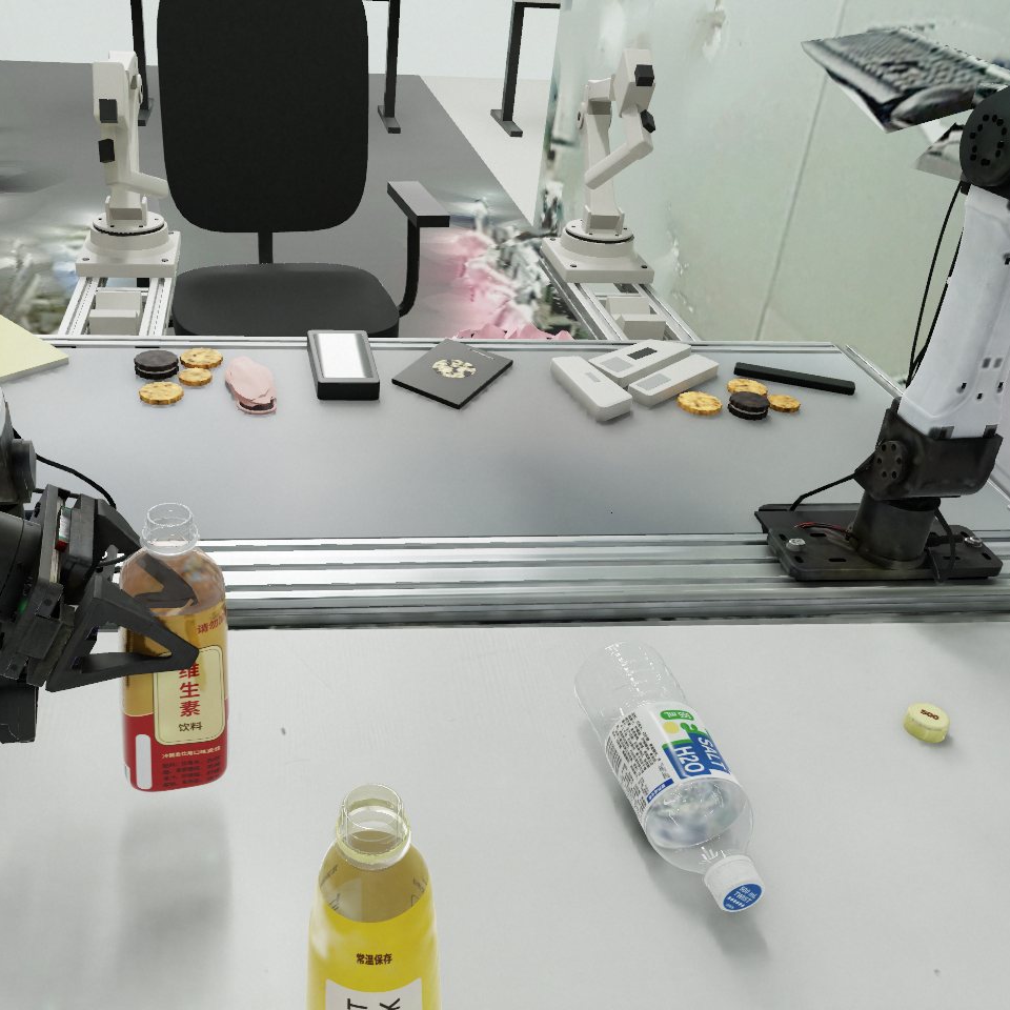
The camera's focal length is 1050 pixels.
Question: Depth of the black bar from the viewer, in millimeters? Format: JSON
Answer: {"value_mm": 1283}

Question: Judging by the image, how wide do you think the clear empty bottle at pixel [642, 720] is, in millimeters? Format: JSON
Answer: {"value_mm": 67}

